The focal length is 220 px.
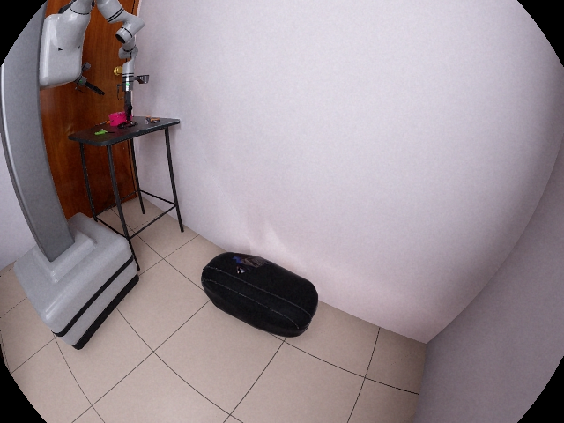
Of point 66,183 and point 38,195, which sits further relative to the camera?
point 66,183

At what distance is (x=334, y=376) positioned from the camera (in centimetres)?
70.1

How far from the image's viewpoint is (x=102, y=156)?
1.174m

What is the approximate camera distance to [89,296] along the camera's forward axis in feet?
1.890

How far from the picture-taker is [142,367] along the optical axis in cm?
58.6

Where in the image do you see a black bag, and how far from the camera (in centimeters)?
(272, 295), 79.3 centimeters

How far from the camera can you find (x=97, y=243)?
2.297ft

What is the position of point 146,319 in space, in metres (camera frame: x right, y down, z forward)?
(-0.617, 0.492, 0.777)

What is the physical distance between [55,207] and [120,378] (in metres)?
0.706

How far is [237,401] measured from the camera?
57.4 cm

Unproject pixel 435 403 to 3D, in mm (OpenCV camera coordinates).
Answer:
(591, 737, 450)

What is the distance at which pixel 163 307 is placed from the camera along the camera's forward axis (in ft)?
2.799

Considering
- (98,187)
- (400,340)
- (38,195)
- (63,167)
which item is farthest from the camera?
(98,187)

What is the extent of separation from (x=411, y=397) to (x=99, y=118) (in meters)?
2.373

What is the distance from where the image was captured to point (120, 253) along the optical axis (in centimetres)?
74.6

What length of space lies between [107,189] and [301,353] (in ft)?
5.609

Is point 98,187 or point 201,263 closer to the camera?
point 201,263

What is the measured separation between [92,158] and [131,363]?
1.344 m
